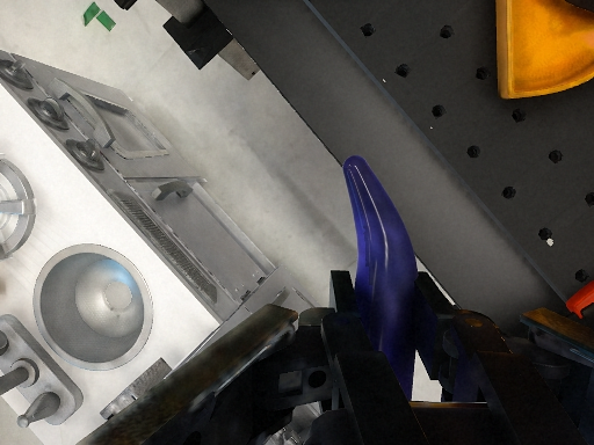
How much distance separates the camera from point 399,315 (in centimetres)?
15.3

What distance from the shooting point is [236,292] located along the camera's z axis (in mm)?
658

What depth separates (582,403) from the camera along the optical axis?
116mm

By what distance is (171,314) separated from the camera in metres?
0.550

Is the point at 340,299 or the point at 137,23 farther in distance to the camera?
the point at 137,23

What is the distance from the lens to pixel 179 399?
87 millimetres

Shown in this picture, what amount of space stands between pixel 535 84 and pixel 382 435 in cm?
17.9

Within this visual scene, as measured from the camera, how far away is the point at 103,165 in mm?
620

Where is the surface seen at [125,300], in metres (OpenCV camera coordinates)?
(-0.237, 0.108, 0.624)

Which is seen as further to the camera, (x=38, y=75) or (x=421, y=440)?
(x=38, y=75)

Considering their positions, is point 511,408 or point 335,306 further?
point 335,306

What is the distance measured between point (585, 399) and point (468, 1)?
17.3cm

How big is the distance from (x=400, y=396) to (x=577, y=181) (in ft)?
0.550

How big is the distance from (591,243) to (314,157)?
0.762 metres

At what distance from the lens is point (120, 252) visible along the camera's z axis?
1.809 feet

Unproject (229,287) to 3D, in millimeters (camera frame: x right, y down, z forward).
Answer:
(-98, 95, 651)

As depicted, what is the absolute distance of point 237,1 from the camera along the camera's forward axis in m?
0.234
